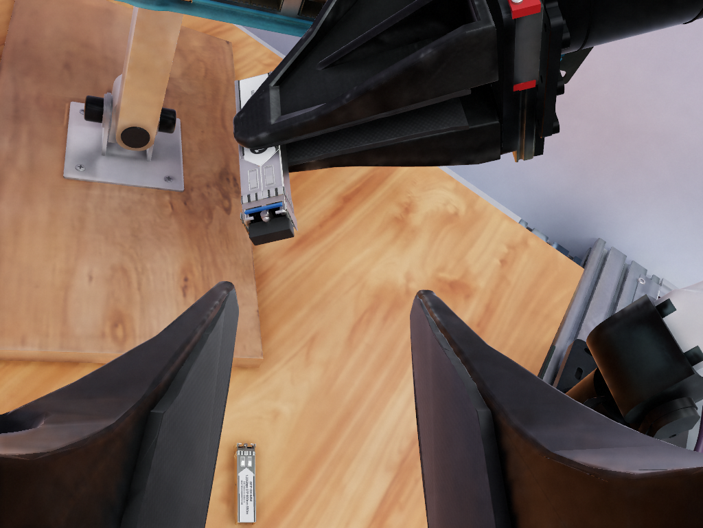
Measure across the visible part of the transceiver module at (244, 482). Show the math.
Physical span ≈ 5.4 cm
Endpoints: (244, 443), (244, 522)
Apparent span = 522 - 443 = 79 px
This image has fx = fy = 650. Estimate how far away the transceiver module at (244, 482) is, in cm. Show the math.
Distance from the camera = focal length · physical span / apparent span = 650 · 5.4 / 79 = 44.4 cm
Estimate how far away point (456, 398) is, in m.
0.101
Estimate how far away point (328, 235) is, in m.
0.647
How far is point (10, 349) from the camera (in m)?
0.445
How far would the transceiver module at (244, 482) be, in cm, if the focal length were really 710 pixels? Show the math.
Distance from the camera = focal length · physical span / apparent span = 710 · 5.4 / 79 = 48.5 cm
